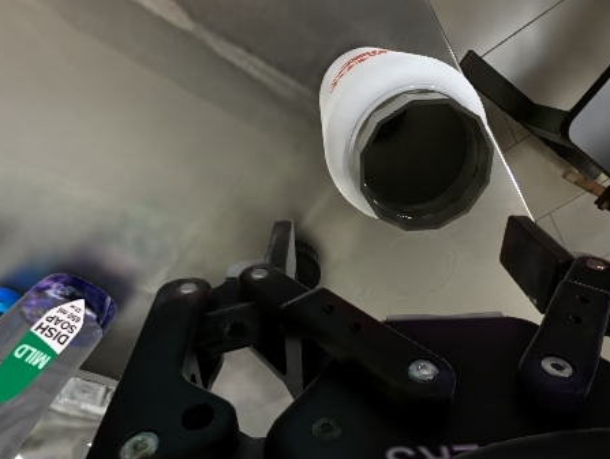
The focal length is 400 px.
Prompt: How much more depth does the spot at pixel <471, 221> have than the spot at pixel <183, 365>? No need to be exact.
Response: In this image, the spot at pixel <471, 221> is behind the spot at pixel <183, 365> by roughly 36cm.

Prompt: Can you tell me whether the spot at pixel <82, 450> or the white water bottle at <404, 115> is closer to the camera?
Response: Of the spot at pixel <82, 450> and the white water bottle at <404, 115>, the one in front from the camera's view is the white water bottle at <404, 115>.

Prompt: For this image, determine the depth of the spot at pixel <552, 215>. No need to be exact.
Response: The spot at pixel <552, 215> lies at roughly 136cm from the camera.

